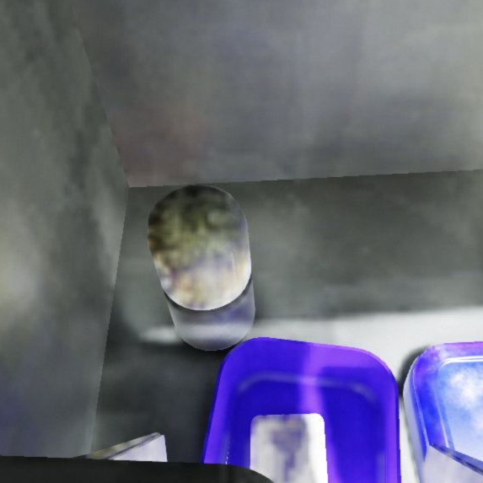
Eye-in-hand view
Query: How much do the fingers need to go left or right to get in line with pixel x=130, y=437?
A: 6 cm right
B: 6 cm left
Result: B: 6 cm left
Query: how far forward must the claw go to be level with pixel x=130, y=437
A: 2 cm
B: 3 cm
Result: B: 3 cm
